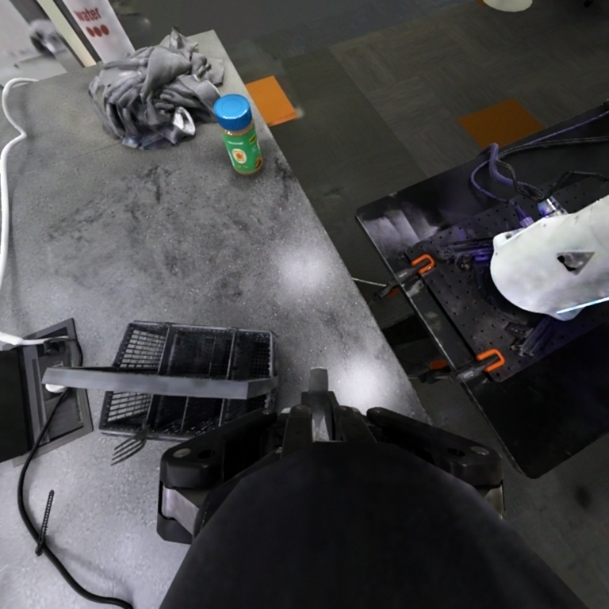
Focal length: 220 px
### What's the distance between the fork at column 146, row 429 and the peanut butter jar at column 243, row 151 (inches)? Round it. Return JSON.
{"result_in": 21}

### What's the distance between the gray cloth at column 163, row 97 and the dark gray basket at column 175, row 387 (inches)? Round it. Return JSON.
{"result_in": 27}

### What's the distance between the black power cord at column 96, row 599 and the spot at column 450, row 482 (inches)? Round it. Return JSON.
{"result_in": 23}

